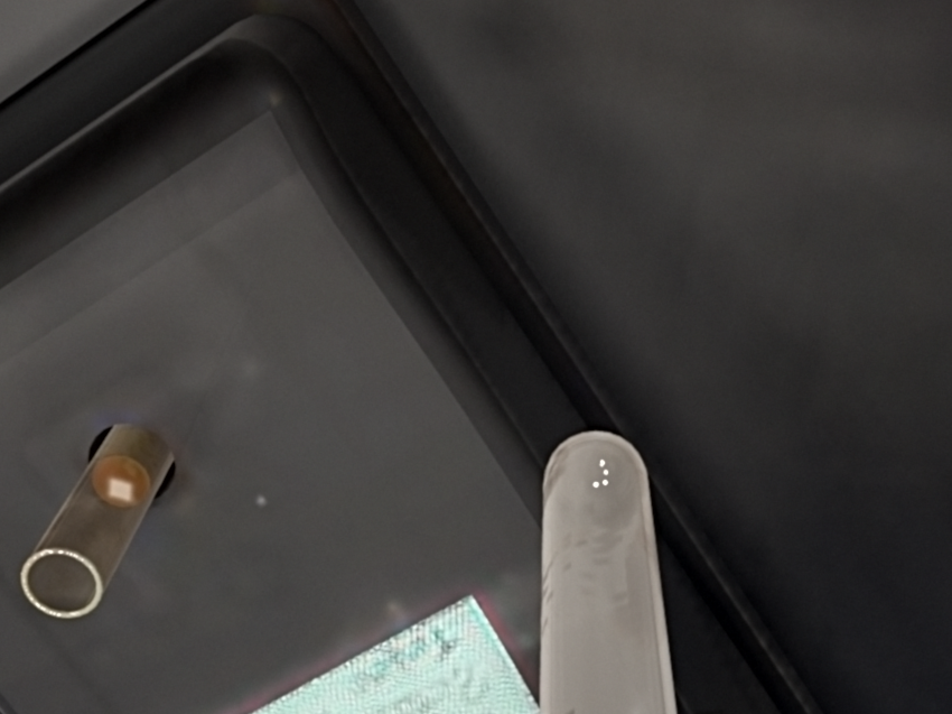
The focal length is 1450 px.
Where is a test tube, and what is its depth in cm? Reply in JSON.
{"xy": [81, 567], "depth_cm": 22.4}
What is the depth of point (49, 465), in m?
0.25
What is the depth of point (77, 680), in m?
0.26
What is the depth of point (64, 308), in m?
0.24
